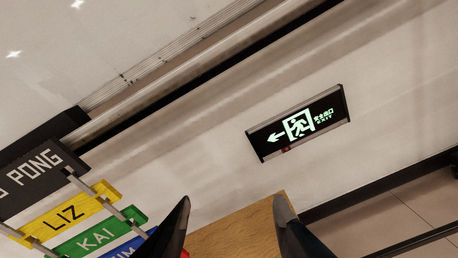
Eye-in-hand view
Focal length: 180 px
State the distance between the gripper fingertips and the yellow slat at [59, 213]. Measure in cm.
28.2cm.
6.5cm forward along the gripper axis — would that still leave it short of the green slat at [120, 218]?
Yes.
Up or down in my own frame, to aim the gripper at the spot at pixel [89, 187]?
Down.
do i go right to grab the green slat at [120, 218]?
No.
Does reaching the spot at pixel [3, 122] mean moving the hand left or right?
Left.
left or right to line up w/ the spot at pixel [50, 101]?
Left.
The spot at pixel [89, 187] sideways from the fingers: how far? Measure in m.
Left 0.181m.
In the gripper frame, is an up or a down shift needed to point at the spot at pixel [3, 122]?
Down.
